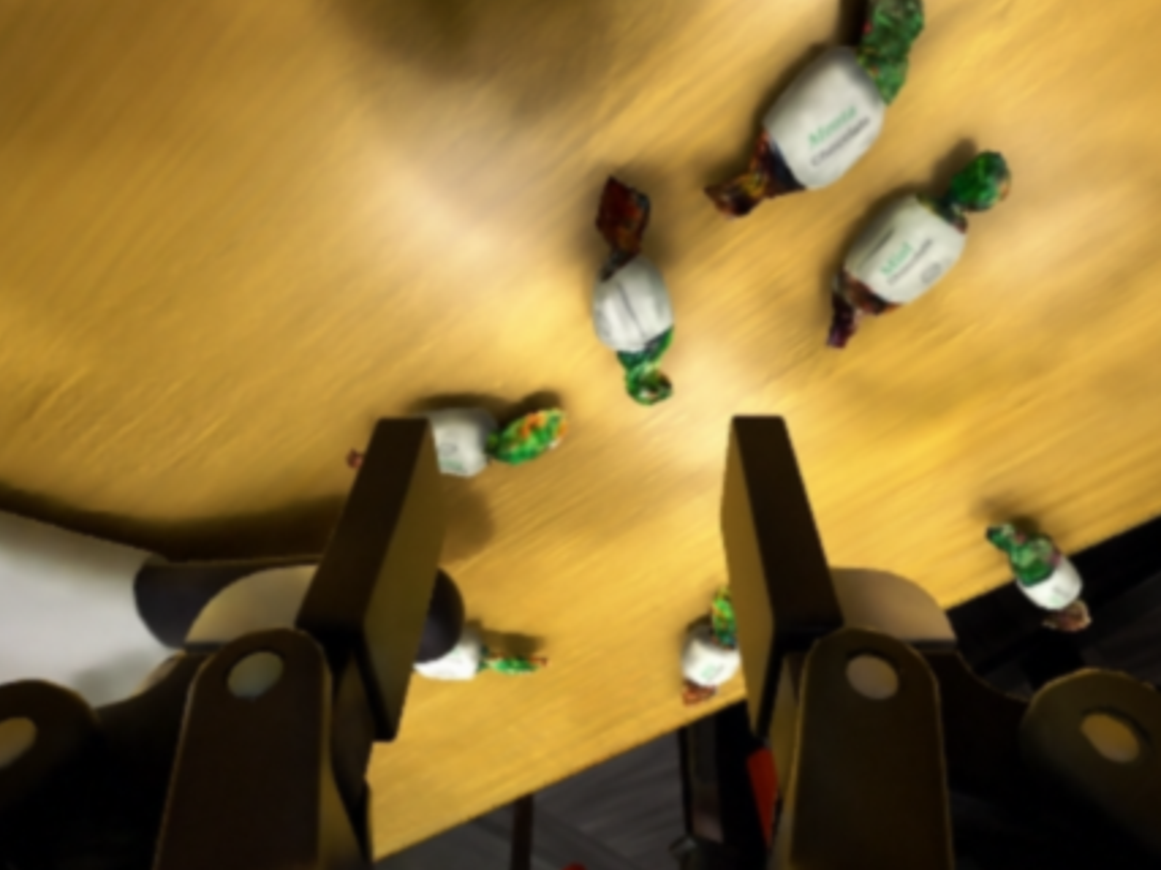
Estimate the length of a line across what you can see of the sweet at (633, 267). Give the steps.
True span ~ 5.3 cm
Opposite edges: (633, 190), (633, 399)
Apparent span = 399 - 190 = 209 px
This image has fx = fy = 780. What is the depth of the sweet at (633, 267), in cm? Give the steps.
Distance = focal length * true span / apparent span = 780 * 5.3 / 209 = 19.8 cm
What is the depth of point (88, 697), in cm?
27.3
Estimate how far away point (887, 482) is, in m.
0.242
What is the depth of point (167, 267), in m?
0.200
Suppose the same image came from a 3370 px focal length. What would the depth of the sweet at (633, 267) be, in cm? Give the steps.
Distance = focal length * true span / apparent span = 3370 * 5.3 / 209 = 85.5 cm
